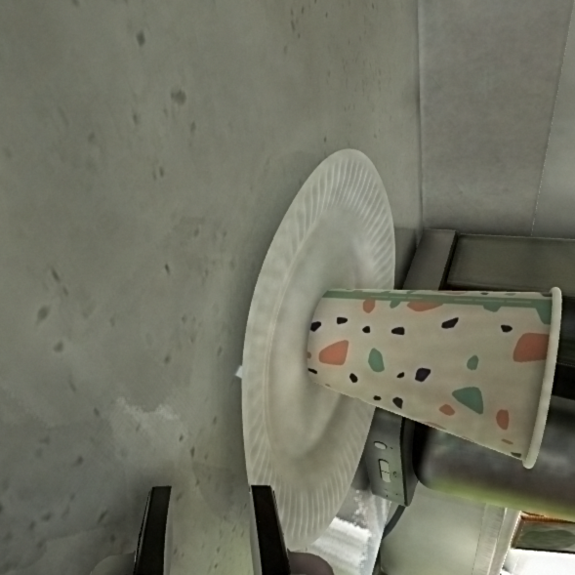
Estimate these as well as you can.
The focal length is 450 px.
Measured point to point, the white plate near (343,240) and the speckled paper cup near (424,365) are 98 millimeters apart.
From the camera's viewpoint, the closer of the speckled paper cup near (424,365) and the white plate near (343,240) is the speckled paper cup.
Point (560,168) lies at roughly 472 millimeters from the camera.
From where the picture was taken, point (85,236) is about 110 millimeters away.
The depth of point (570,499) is 380 millimeters.
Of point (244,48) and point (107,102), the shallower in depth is point (107,102).
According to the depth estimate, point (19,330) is 95 millimeters from the camera.
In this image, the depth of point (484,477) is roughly 397 millimeters.
